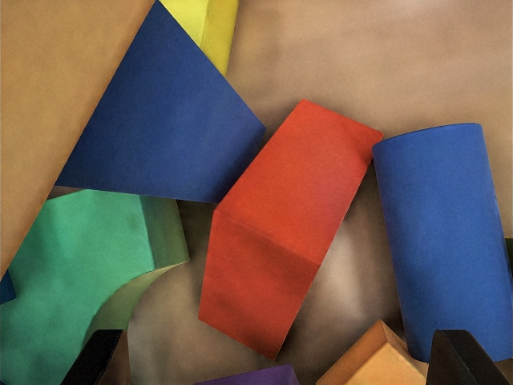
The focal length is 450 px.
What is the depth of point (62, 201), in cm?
16.7
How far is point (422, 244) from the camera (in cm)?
14.5
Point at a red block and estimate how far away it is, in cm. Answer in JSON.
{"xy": [256, 234], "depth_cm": 13.7}
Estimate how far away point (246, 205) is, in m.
0.143
